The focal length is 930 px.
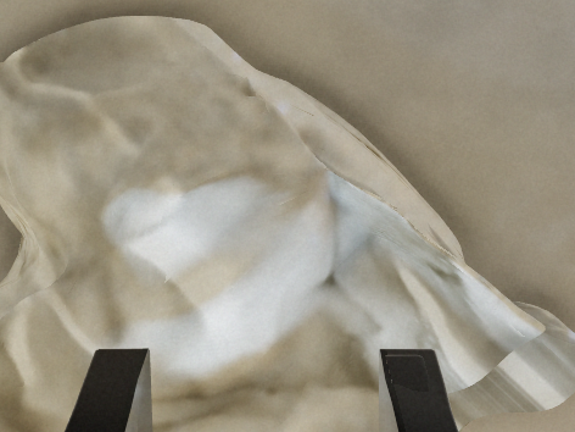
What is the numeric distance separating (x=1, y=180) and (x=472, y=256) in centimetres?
15.7

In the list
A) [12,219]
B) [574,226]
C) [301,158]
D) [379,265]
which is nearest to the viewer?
[301,158]

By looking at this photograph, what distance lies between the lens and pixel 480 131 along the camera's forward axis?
0.306 meters

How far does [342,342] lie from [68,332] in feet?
0.243

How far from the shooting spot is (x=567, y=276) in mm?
323

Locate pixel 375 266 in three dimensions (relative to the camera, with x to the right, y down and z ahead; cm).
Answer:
(2.3, 1.3, 24.3)

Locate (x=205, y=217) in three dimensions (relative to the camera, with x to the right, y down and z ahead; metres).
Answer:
(-0.019, 0.000, 0.210)

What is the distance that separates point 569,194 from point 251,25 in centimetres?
12.0

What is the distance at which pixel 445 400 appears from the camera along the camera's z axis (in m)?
0.111

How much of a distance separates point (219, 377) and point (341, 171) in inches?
2.43

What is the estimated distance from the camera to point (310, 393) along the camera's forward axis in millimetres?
247

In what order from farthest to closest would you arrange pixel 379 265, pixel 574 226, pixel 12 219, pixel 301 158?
pixel 574 226 → pixel 12 219 → pixel 379 265 → pixel 301 158

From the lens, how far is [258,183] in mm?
208

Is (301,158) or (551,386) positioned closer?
(301,158)

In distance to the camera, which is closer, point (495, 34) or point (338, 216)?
point (338, 216)

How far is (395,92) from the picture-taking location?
0.301m

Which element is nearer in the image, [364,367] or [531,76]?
[364,367]

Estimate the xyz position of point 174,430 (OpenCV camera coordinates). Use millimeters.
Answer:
(-29, 55, 242)

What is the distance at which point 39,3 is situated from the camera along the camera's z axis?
11.40 inches

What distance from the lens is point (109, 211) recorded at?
21.7cm

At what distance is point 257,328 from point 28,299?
56 mm

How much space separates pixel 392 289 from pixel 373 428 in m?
0.041

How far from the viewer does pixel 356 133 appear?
0.283 m
